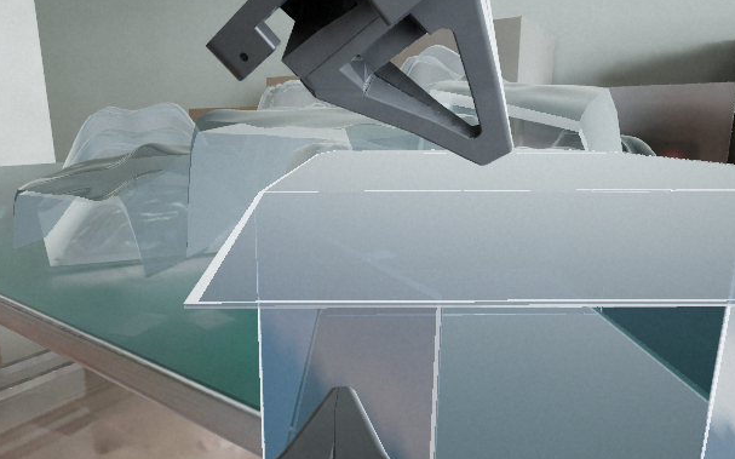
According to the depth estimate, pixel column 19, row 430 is 139cm from the camera.
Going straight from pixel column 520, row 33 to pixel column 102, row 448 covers 170cm.
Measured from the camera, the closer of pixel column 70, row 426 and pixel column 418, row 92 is pixel column 418, row 92.
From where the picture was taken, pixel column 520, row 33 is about 151cm away.
